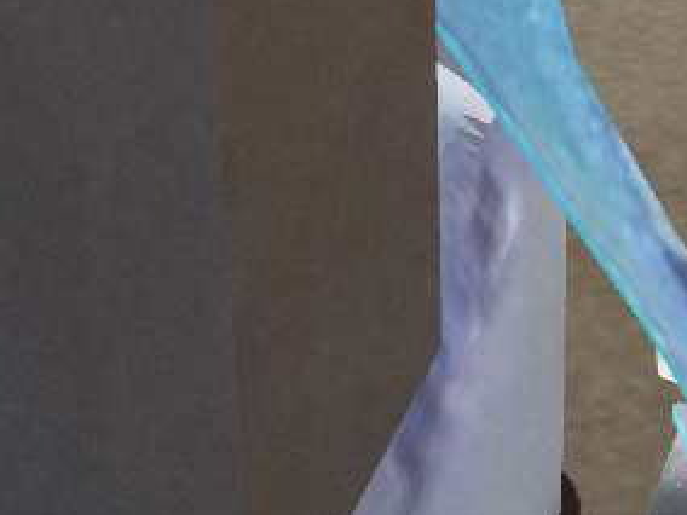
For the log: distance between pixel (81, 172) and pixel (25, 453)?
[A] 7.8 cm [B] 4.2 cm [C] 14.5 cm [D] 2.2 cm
[A]

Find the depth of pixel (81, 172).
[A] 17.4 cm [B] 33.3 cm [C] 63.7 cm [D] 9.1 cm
[C]

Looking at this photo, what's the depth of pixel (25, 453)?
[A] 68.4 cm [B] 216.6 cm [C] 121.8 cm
[A]

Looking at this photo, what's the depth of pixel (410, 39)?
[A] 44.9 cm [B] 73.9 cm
[B]

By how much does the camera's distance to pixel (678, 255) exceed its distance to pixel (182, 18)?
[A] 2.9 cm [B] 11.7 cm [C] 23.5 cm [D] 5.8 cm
[C]

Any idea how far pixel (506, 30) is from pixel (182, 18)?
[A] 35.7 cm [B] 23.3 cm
[B]

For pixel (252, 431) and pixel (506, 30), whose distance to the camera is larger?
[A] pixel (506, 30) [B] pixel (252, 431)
[A]

